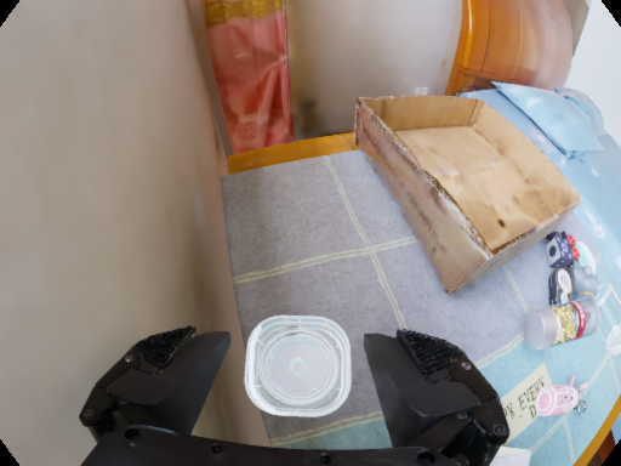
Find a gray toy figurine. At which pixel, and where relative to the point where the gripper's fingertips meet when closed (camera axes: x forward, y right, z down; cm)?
(586, 285), offset (0.8, 34.2, 0.1)

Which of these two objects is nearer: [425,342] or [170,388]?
[170,388]

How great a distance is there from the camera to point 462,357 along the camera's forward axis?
0.301 ft

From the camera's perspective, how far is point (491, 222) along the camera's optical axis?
0.836 feet

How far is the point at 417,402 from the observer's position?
6.9cm

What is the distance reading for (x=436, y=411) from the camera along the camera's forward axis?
0.204ft

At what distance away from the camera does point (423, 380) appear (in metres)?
0.082

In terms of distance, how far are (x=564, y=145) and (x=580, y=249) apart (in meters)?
0.737

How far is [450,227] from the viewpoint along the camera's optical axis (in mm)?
196

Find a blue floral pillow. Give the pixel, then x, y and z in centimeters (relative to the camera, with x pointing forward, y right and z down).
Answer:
[560,123], at (59.1, 97.9, -42.9)

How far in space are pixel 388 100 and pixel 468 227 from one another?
8.61 inches

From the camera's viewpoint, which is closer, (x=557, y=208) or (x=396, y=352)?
(x=396, y=352)

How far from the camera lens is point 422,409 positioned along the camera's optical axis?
0.212 feet

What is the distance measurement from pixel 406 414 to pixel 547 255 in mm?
332

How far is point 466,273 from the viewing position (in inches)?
7.33

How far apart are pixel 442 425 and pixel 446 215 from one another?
176 mm

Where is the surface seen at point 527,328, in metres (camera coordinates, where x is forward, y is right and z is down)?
(0.184, 0.222, 0.097)

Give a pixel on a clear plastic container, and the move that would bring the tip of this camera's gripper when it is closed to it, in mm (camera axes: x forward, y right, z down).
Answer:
(290, 381), offset (-18, -4, 35)

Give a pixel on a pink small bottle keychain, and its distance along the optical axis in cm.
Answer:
(550, 392), 13.1 cm

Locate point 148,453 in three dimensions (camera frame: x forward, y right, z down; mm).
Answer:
(33, -35, 48)

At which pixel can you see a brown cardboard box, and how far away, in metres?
(433, 165), 0.304 metres
